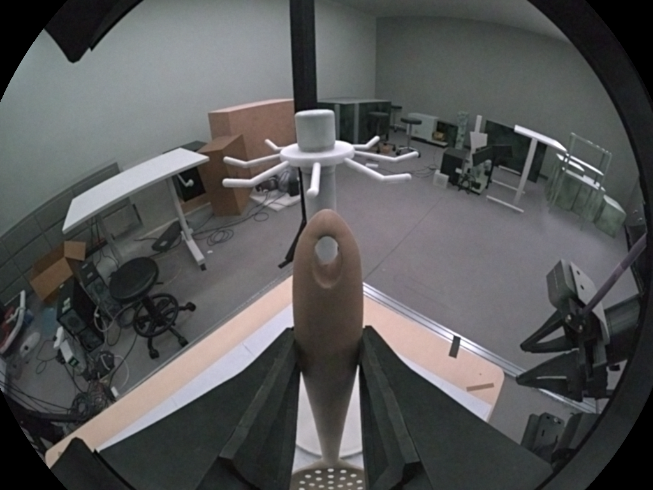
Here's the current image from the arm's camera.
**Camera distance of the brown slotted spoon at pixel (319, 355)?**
Looks like 7.6 cm.

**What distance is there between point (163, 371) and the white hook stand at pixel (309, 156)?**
It comes to 58.1 cm.

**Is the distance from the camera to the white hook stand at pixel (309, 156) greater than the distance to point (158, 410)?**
no

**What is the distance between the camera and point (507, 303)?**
Around 130.9 cm.

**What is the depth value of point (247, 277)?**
Roughly 157.3 cm from the viewpoint.

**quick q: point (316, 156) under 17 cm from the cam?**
yes

